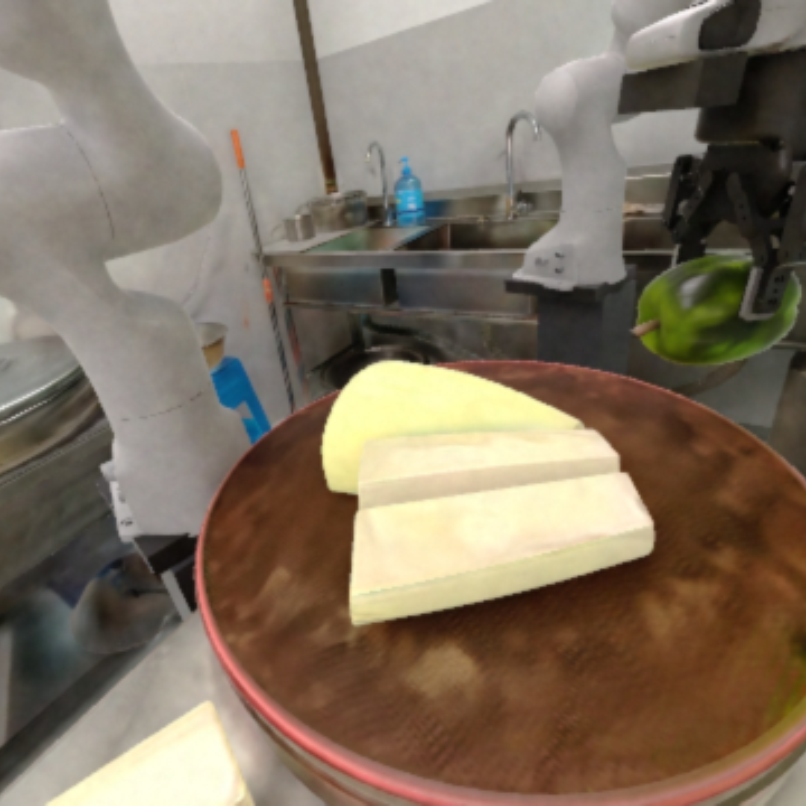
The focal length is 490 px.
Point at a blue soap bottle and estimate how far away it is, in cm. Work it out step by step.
Location: (413, 198)
Edges: (405, 156), (411, 225)
Size in pixels = √((411 − 405)² + (225 − 156)²) = 69 px
Actual size ≈ 26.9 cm
Depth = focal length × actual size / size in pixels = 490 × 26.9 / 69 = 191.0 cm
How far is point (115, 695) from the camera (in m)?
0.395
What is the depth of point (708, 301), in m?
0.361
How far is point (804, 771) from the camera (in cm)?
28.1
